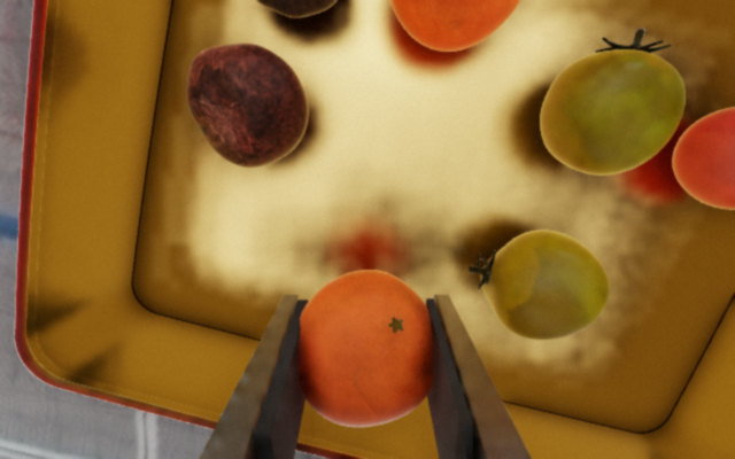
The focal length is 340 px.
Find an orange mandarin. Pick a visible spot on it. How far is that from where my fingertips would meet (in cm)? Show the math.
Where the fingertips would meet: pixel (366, 330), depth ~ 10.0 cm
Orange mandarin: pixel (341, 323), depth ~ 8.0 cm
Ahead = object depth - fingertip depth = 8.0 - 10.0 = -2.0 cm
Right of the fingertips ~ -0.6 cm
Down from the fingertips ~ -0.8 cm
Distance = sqrt(ahead**2 + right**2 + down**2) = sqrt((-2.0)**2 + (-0.6)**2 + (-0.8)**2) = 2.2 cm
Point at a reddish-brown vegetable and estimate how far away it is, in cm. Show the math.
Position in the image: (264, 123)
Opposite edges: (197, 126), (297, 76)
Apparent size = sqrt((297 - 197)**2 + (126 - 76)**2) = 112 px
Actual size ~ 3.4 cm
Depth = focal length * actual size / apparent size = 340 * 3.4 / 112 = 10.3 cm
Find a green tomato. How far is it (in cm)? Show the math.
Position in the image: (571, 293)
Opposite edges: (519, 235), (569, 336)
Apparent size = sqrt((569 - 519)**2 + (336 - 235)**2) = 113 px
Actual size ~ 3.4 cm
Depth = focal length * actual size / apparent size = 340 * 3.4 / 113 = 10.2 cm
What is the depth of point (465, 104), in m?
0.124
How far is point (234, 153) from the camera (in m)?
0.106
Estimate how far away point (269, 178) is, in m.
0.129
